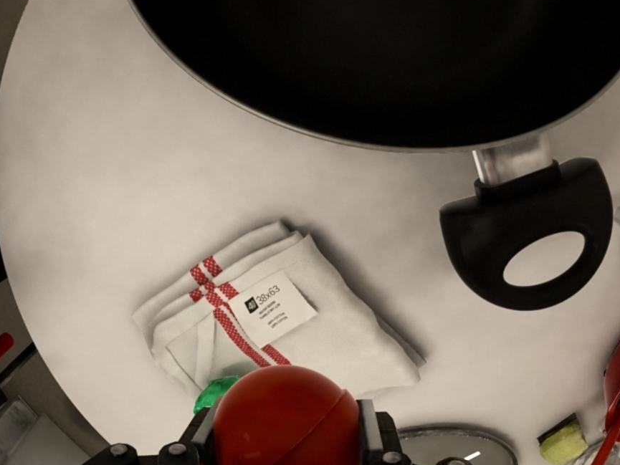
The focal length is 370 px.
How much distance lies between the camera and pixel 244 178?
244 millimetres

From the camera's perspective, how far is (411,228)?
24.6cm

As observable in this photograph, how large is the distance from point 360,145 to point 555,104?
9.2 cm

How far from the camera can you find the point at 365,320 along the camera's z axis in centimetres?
24.0

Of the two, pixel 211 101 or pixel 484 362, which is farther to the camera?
pixel 484 362

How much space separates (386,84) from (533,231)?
129 mm

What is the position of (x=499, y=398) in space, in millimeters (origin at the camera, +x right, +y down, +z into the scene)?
(175, 155, 293)

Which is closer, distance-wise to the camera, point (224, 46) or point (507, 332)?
point (224, 46)

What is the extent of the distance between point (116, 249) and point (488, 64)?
298 millimetres

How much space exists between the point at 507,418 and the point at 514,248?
0.272 m

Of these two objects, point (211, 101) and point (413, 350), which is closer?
point (211, 101)

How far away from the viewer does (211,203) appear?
0.252 metres

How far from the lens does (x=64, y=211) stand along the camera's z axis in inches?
10.42

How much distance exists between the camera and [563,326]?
0.860 feet

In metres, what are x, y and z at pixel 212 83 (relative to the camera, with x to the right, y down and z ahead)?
(-0.036, -0.054, 0.126)

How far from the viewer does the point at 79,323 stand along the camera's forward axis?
30.3 centimetres

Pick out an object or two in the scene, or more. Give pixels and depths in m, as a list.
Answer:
- red ball (241, 431): 0.101 m
- yellow-green sponge (559, 447): 0.287 m

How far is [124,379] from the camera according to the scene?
0.322m
